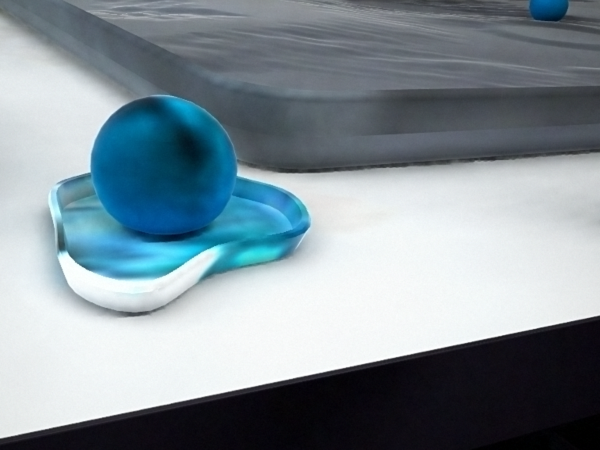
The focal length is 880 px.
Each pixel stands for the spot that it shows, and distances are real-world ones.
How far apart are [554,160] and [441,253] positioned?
123 millimetres

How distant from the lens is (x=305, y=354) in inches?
6.71

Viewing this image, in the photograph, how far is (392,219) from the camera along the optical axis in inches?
9.89

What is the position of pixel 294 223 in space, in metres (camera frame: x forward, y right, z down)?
(0.228, -0.001, 0.000)

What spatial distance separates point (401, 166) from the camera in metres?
0.304

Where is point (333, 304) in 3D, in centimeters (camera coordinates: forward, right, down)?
(19.3, 0.7, 1.7)

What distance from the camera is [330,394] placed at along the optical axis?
0.166 metres

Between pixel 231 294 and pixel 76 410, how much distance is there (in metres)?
0.056

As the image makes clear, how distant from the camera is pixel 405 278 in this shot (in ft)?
0.693

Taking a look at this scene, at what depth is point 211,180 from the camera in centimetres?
20.5

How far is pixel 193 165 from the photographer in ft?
0.659

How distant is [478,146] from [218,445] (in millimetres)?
190

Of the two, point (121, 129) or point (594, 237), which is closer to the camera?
point (121, 129)

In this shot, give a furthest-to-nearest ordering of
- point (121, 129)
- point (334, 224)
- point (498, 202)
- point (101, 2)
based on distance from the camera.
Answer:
point (101, 2) > point (498, 202) > point (334, 224) > point (121, 129)

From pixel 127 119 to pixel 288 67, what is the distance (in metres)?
0.263

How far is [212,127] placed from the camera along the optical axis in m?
0.207

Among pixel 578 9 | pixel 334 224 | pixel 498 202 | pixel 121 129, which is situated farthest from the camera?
pixel 578 9

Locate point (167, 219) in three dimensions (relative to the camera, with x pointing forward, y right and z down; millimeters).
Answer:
(207, -31, -1)

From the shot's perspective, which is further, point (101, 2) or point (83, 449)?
point (101, 2)

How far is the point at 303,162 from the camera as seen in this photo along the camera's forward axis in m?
0.282

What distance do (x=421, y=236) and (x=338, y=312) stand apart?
5.8cm

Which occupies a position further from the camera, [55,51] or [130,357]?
[55,51]

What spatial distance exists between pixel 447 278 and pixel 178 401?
87mm
